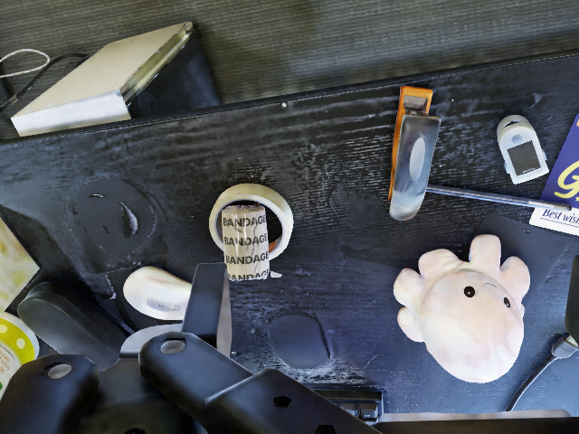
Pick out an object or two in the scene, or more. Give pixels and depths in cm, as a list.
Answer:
- wrapped roll (253,252): 69.0 cm
- pen (452,190): 67.5 cm
- pulse oximeter (523,164): 61.9 cm
- cream masking tape roll (242,189): 70.5 cm
- white computer mouse (169,305): 78.8 cm

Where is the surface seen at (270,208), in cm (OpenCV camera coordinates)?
(-2.1, -1.0, 70.1)

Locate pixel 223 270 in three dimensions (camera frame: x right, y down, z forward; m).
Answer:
(-0.016, 0.013, 0.150)

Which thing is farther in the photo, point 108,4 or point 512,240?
point 108,4

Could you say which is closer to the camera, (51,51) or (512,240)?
(512,240)

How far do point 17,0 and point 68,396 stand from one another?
151.3cm

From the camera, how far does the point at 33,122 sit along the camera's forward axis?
1035 millimetres

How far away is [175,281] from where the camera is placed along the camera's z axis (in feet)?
2.60

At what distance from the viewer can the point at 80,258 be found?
812mm

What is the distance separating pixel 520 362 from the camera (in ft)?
2.60

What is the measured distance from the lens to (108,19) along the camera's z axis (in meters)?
1.40

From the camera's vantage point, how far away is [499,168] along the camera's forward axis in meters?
0.66

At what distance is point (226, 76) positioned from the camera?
1.42 metres

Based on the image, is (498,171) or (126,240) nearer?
(498,171)

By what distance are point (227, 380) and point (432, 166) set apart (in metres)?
0.60

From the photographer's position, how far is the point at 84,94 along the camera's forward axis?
102.3 centimetres

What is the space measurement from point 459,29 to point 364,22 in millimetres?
195

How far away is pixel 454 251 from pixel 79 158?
1.467 ft
